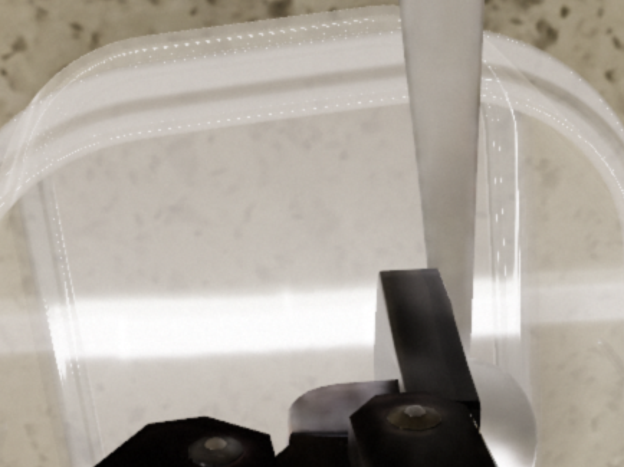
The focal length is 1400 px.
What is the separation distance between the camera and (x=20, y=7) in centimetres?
27.8

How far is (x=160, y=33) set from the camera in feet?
0.93

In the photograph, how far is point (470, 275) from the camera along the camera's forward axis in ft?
0.88

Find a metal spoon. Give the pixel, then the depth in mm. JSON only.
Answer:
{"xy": [450, 75], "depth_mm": 226}

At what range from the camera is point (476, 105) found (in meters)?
0.23
